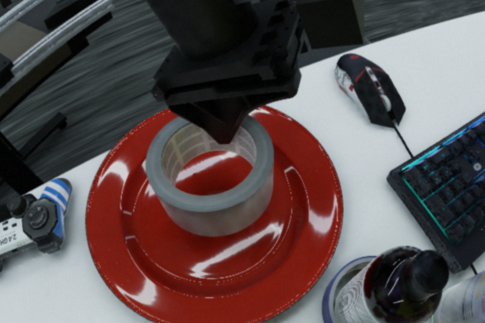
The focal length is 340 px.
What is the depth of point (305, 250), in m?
0.297
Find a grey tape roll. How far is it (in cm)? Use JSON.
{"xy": [254, 140], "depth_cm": 26.5}
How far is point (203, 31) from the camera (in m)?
0.178
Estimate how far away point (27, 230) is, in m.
0.308
